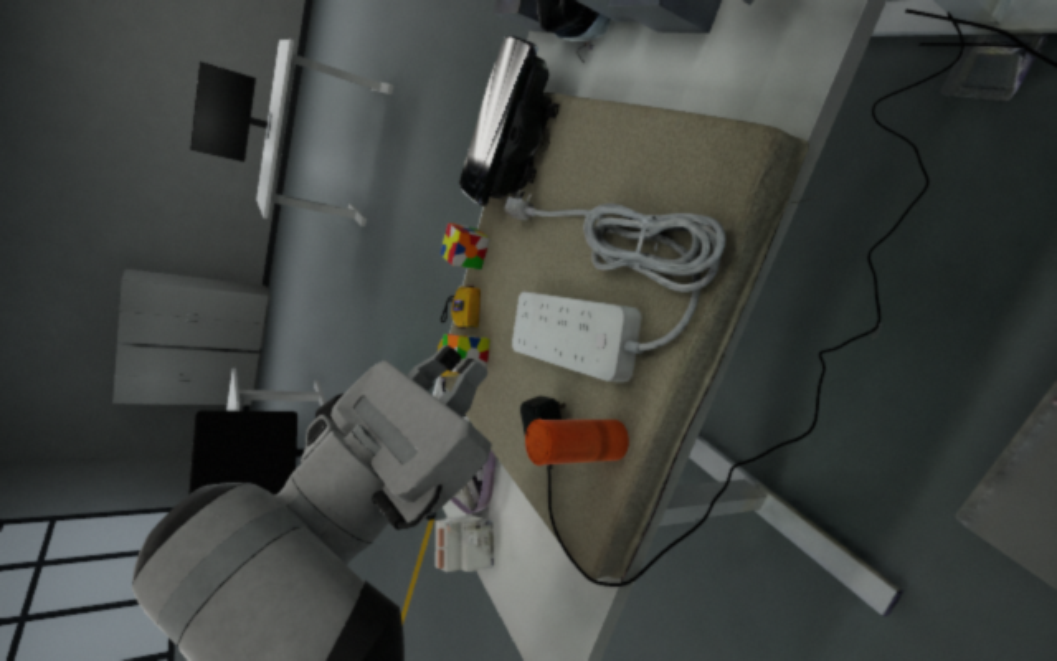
1. teleop here, will the orange cylinder near <606, 435> fit between the pads at 3.1 cm open?
Nope.
2. Need the farther of the yellow tape measure near <468, 309> and the white power strip near <583, 332> from the camera.
The yellow tape measure.
3. Quick check: width of the white circuit breaker near <469, 547>? Roughly is fine.
~9 cm.
4. More than 10 cm wide: is that true of the puzzle cube near <466, 243>?
Nope.
5. I need the length of the orange cylinder near <606, 435>. Roughly is fine.
~11 cm.
